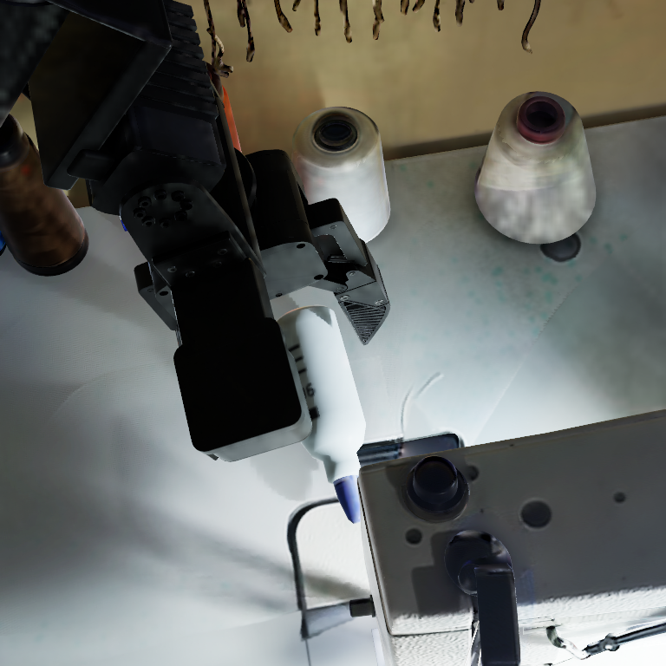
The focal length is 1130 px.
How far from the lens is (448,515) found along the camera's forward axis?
42.3 centimetres

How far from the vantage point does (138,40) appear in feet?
1.231

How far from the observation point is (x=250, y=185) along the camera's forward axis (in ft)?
1.691

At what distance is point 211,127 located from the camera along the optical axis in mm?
440

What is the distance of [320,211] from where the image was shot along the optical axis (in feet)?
1.816

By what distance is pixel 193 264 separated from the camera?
46.3cm

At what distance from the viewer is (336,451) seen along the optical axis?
0.652 meters

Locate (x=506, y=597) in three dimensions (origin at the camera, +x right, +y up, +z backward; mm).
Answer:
(60, -91, -389)

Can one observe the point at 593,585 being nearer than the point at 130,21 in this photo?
No

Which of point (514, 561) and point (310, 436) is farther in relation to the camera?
point (310, 436)

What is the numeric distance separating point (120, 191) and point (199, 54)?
0.070 meters

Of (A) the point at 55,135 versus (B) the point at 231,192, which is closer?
(A) the point at 55,135

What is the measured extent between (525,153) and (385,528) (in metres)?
0.324

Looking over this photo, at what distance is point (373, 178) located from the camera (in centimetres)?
67.5

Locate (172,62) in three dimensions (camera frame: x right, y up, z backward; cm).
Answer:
(-6.4, 10.7, -44.6)

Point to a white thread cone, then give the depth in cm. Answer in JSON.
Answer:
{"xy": [521, 201], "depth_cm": 70.4}

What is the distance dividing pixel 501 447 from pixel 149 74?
0.191 meters

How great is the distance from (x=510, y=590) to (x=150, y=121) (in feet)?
0.703
